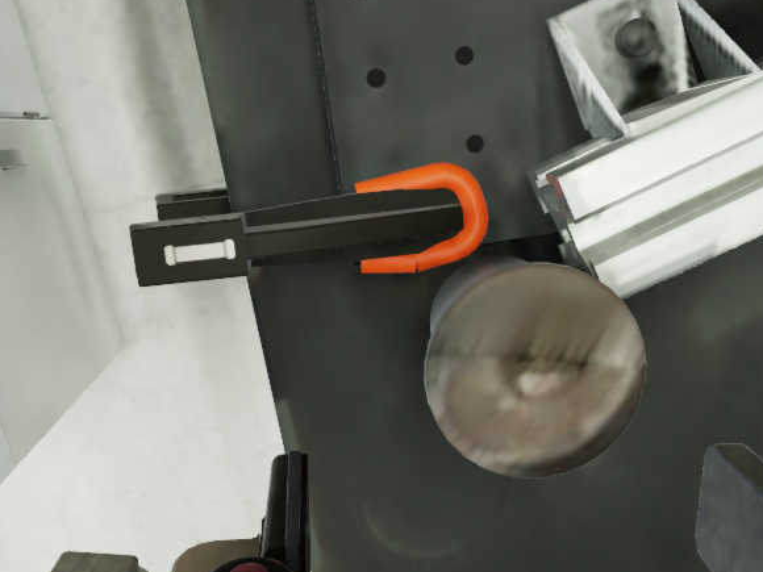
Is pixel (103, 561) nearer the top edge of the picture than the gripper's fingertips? no
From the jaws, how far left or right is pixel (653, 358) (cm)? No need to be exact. 8 cm right
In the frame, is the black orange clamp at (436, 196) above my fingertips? yes
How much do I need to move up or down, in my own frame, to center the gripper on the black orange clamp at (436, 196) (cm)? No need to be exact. 3 cm up
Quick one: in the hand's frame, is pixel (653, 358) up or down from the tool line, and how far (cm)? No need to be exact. 2 cm down
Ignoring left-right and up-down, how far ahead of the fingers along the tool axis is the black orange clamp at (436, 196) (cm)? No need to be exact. 12 cm
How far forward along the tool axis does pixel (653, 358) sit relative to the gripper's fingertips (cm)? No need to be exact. 14 cm
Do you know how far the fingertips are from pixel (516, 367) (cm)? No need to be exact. 7 cm
